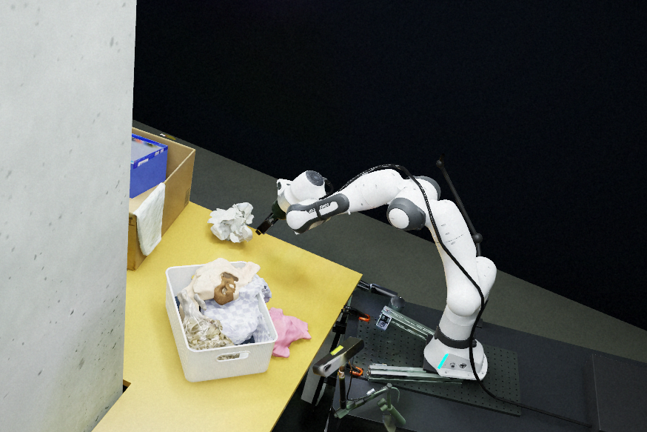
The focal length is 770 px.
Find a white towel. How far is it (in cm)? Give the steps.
Pixel: (231, 226)
Opposite edges: (229, 208), (233, 242)
Span in pixels = sqrt((233 - 229)^2 + (242 - 208)^2) = 34 px
True span: about 13.5 cm
Depth = focal length * true span / span in pixels = 770 * 13.5 / 34 = 305.7 cm
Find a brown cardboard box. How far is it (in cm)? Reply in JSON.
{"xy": [173, 187], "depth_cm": 284.8}
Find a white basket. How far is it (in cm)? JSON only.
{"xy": [194, 361], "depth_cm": 237.7}
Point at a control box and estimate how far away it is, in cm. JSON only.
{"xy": [620, 408], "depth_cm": 265.6}
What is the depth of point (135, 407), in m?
2.342
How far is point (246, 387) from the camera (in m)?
2.488
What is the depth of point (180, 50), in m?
4.344
